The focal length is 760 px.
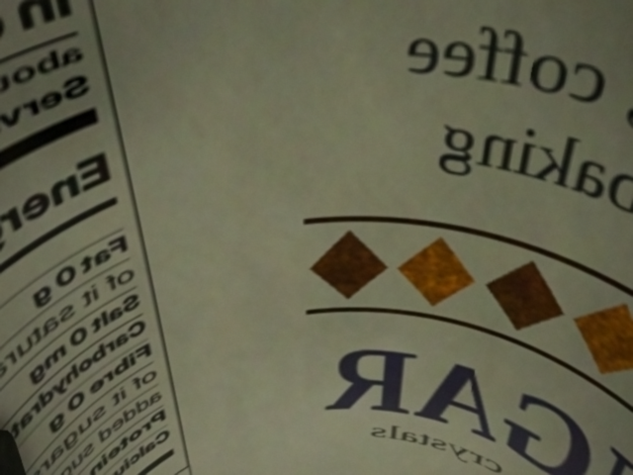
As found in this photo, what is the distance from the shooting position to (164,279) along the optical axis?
86mm

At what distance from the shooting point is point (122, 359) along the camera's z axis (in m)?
0.088

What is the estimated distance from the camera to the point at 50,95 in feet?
0.215

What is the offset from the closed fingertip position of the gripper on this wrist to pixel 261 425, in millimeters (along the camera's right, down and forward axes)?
(-13, 4, 26)

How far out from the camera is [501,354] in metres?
0.097

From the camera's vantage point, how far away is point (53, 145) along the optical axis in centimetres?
6.8

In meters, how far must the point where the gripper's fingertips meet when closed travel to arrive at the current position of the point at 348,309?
0.019

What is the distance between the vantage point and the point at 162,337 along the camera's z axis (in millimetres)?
91

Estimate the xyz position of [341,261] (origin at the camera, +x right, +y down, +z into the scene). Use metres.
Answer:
(0.003, 0.003, 0.093)

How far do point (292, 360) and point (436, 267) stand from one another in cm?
2.5

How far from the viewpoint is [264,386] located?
106 millimetres

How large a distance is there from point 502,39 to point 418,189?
20 mm

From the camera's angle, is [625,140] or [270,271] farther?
[270,271]

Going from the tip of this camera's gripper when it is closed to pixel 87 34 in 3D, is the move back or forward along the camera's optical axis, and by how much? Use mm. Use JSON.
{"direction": "back", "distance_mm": 19}

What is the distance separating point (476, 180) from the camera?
0.270 ft

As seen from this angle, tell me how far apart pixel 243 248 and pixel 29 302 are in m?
0.025

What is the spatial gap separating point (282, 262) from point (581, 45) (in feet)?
0.136

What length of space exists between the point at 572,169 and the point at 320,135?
1.02 inches

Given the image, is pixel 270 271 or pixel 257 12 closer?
pixel 257 12

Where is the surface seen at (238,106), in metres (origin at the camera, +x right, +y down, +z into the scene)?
(-0.008, -0.013, 0.077)

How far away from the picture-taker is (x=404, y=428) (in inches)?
4.47

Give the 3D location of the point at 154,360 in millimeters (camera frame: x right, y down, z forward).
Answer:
(-19, 15, 92)

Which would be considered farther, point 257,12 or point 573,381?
point 573,381

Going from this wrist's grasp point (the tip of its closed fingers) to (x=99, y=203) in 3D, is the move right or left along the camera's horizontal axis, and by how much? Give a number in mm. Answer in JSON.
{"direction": "left", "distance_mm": 26}
